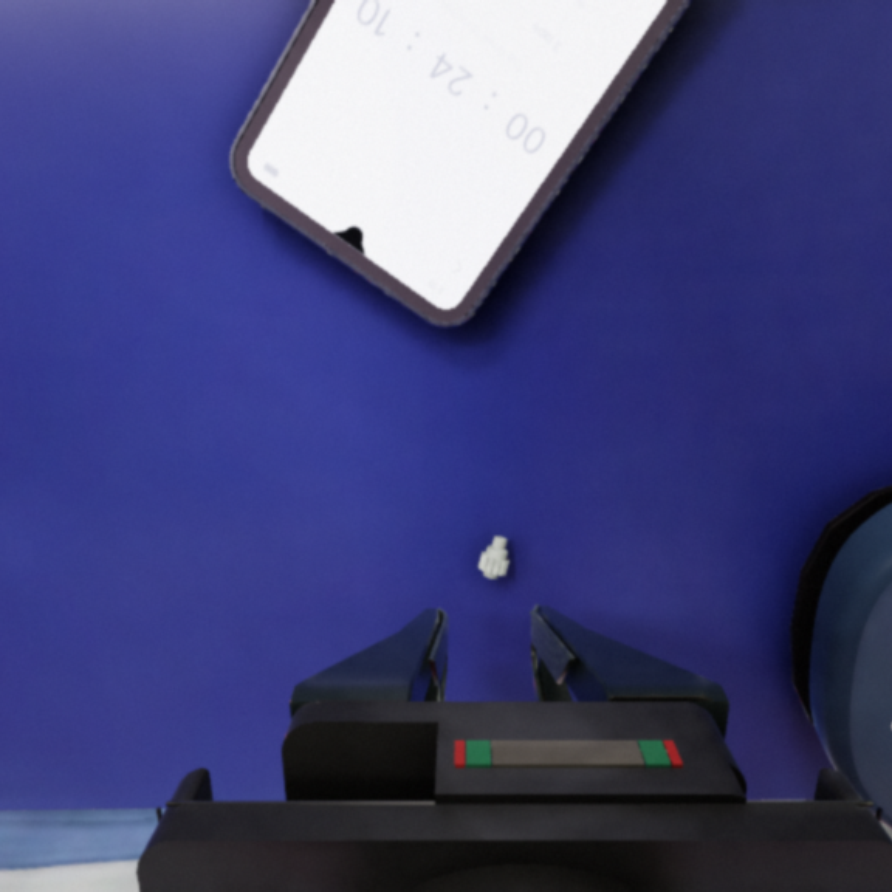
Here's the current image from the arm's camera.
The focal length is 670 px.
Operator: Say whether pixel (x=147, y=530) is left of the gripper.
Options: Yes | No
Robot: Yes
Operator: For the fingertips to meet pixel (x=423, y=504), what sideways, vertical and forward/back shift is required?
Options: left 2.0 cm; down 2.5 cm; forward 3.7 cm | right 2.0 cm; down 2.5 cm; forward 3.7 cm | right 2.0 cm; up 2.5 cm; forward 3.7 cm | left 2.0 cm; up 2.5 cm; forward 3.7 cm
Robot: left 2.0 cm; up 2.5 cm; forward 3.7 cm
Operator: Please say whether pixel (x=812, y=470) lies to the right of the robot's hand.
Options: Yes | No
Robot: Yes
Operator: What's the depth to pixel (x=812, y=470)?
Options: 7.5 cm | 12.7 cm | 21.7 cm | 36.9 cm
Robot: 21.7 cm
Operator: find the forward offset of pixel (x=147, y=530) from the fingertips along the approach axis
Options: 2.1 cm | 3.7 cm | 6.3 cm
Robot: 3.7 cm
